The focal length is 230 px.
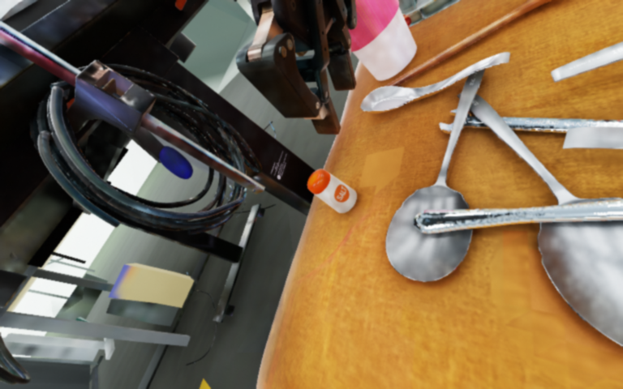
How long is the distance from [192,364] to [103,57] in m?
1.35

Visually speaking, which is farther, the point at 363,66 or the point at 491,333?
the point at 363,66

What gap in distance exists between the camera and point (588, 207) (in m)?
0.13

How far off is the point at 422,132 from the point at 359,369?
0.24m

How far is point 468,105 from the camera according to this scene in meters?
0.22

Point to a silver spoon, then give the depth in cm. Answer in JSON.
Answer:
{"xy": [388, 96], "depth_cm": 31.7}

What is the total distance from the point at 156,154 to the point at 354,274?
0.23 metres

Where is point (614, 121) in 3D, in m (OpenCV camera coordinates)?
(0.198, -0.047, 0.153)

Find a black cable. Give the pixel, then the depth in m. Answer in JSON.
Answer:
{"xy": [192, 106], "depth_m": 0.254}

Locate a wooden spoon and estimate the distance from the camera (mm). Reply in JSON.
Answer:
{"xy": [438, 58], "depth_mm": 286}

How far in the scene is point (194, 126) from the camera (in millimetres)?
285

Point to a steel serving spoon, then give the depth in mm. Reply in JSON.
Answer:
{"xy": [414, 245], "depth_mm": 196}

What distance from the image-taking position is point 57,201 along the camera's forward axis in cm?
53.4

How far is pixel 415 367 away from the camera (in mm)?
162

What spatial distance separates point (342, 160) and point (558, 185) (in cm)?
23.0

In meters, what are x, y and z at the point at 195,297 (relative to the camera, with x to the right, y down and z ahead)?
(-0.730, 0.643, 1.465)

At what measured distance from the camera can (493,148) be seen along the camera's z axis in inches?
7.94

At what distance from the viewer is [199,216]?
20.8 cm

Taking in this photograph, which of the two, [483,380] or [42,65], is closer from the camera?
[483,380]

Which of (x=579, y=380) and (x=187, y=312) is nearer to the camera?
(x=579, y=380)

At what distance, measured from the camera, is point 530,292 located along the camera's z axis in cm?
14.3

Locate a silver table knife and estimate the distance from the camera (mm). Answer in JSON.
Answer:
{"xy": [440, 221], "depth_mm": 181}
